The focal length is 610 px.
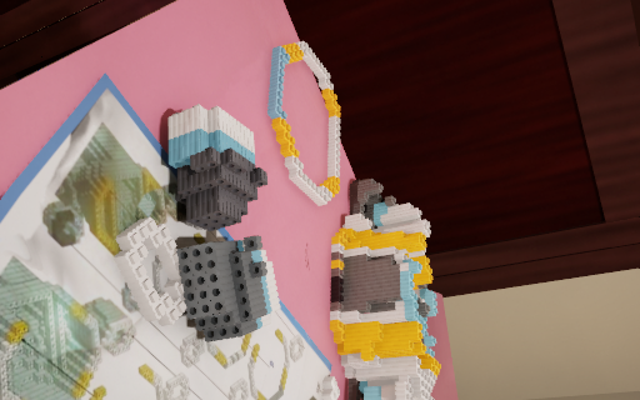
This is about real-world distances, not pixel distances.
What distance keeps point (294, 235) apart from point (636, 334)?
1.37 metres

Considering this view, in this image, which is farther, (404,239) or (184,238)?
(404,239)

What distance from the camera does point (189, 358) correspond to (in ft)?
0.83

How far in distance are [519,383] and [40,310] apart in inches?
63.69

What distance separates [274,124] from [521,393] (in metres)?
1.50

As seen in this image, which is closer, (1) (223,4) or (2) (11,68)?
(1) (223,4)

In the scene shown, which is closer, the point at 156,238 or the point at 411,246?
the point at 156,238

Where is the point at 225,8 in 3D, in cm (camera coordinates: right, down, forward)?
(-5.4, -10.9, 34.7)

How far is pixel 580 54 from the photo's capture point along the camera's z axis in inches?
25.66

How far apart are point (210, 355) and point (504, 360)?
4.857 feet

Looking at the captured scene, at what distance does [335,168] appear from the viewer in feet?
1.40

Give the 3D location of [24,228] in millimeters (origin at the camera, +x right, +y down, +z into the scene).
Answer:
(-94, 9, 195)

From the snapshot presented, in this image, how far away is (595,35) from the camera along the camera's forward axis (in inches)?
25.14

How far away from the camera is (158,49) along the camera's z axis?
28.1cm

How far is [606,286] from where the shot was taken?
1425 mm

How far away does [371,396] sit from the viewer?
0.37 meters

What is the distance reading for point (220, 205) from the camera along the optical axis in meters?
0.25
